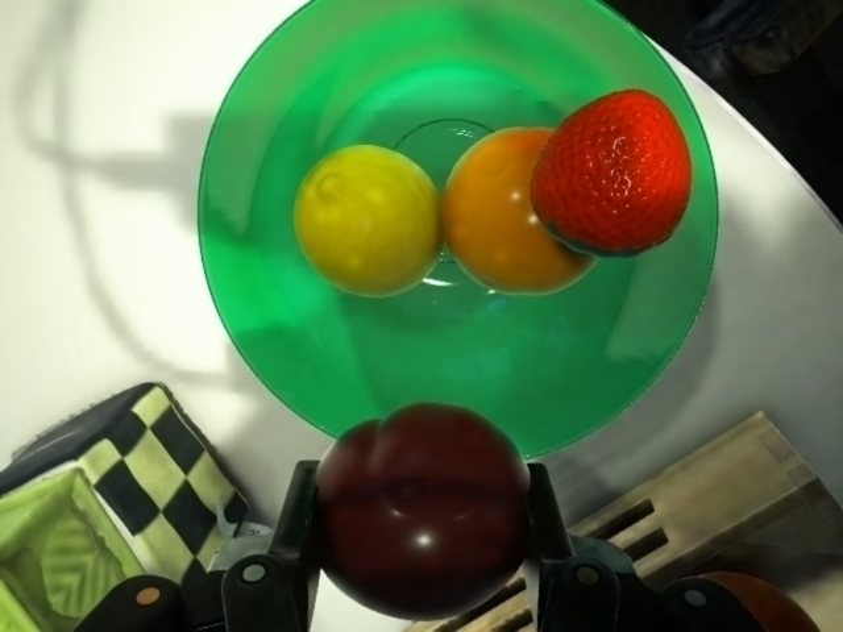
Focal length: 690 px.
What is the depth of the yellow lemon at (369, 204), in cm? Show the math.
Real size ≈ 5.3 cm
Edge pixels: (369, 144), (369, 297)
Size in pixels = 297 − 144 = 153 px
Distance = focal length × real size ÷ size in pixels = 690 × 5.3 ÷ 153 = 23.9 cm
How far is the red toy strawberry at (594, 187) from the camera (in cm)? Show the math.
Real size ≈ 4.5 cm
Edge pixels: (537, 217), (686, 142)
Size in pixels = √((686 − 537)² + (217 − 142)²) = 167 px
Distance = focal length × real size ÷ size in pixels = 690 × 4.5 ÷ 167 = 18.6 cm
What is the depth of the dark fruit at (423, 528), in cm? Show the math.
Real size ≈ 4.8 cm
Edge pixels: (423, 401), (423, 621)
Size in pixels = 621 − 401 = 220 px
Distance = focal length × real size ÷ size in pixels = 690 × 4.8 ÷ 220 = 15.1 cm
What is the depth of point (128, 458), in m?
0.269
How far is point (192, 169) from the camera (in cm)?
28.0
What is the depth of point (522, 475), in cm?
16.0
